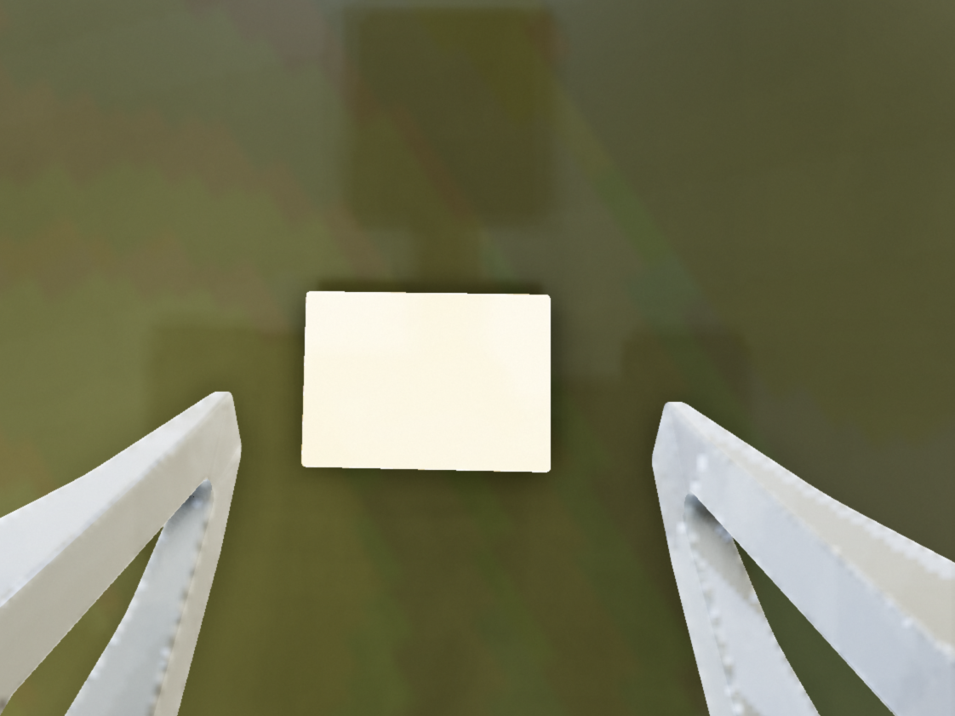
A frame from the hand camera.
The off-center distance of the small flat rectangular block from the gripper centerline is 7 mm left.
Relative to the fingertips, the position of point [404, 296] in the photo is higher.
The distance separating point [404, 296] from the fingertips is 27 mm.
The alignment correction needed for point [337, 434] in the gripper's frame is 20 mm left and 10 mm down.
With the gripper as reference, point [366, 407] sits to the left.
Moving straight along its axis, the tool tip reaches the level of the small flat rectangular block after 10 mm.
